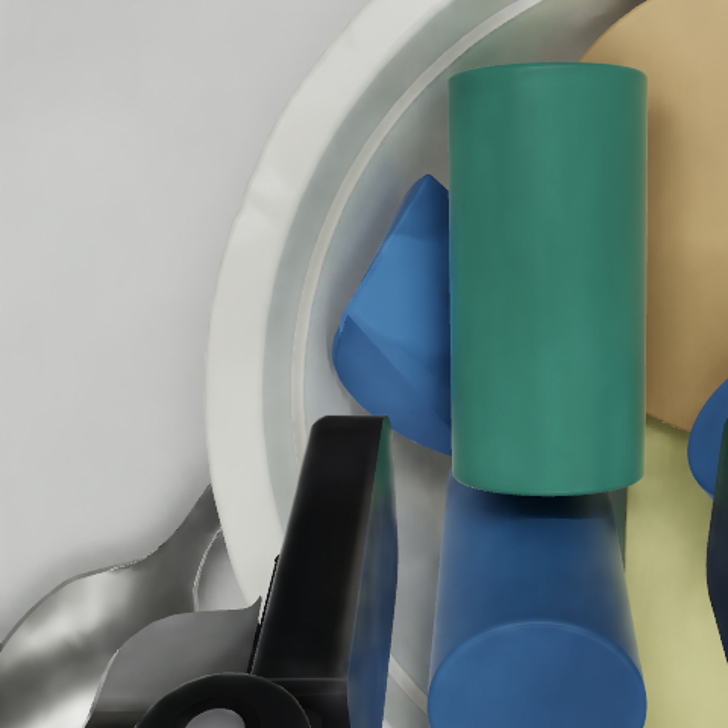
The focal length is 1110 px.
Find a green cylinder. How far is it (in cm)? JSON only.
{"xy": [520, 172], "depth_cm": 15.2}
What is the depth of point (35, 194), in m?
0.212
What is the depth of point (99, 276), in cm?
21.2
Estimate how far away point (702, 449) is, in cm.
15.7
